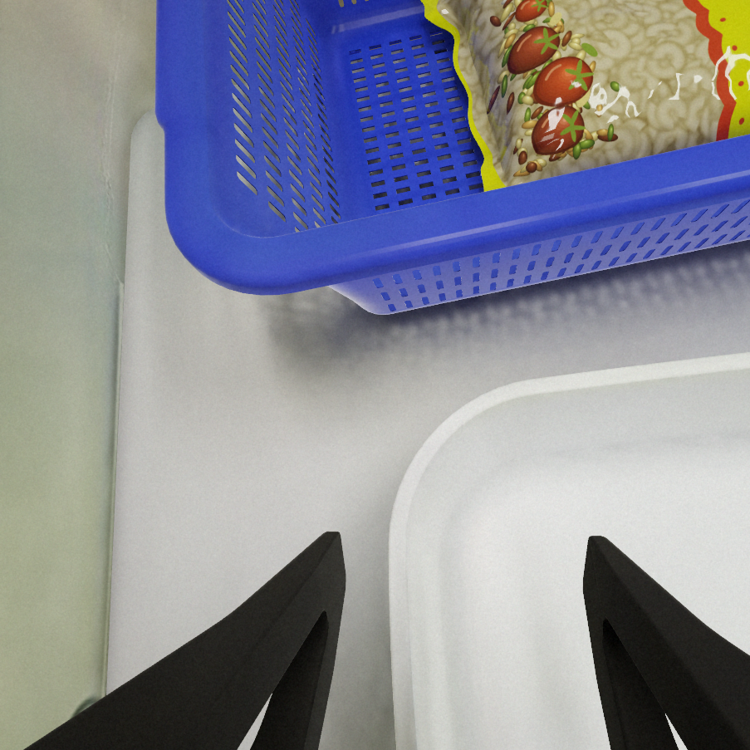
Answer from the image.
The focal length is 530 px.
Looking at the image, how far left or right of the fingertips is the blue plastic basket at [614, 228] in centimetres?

5.2 to the right

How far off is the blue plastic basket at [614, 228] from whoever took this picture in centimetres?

18.8

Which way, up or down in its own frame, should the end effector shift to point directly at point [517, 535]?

down

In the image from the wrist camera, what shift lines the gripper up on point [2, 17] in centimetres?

20.6 to the left, 12.0 up

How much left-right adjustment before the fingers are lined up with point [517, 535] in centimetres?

2.4 to the right

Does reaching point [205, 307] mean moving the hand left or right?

left

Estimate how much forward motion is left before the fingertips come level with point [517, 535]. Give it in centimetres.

8.1

